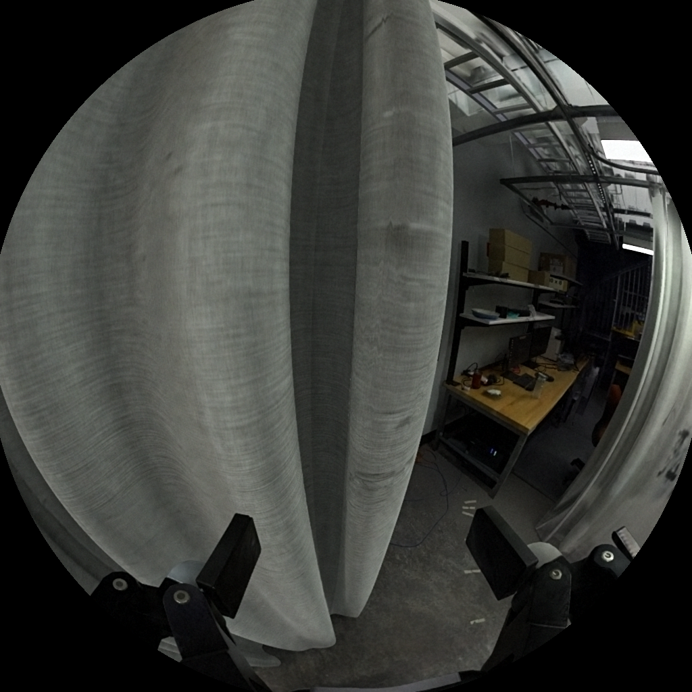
1. does the camera sit more than 6 in from the surface at <297, 186>
(Y/N)
Y
2. does the camera sit more than 3 in from the surface at <413, 372>
(Y/N)
Y
3. does the camera sit more than 25 in from the surface at <299, 324>
(Y/N)
N
